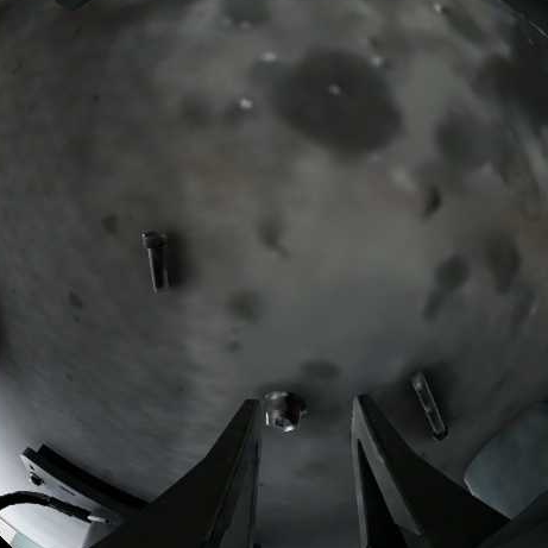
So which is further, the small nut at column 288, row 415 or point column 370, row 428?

small nut at column 288, row 415

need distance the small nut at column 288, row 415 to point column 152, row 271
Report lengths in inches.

2.9

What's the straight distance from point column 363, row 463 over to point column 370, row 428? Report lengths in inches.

0.8

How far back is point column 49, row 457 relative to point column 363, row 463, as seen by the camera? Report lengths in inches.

2.6

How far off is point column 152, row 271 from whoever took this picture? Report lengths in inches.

3.5

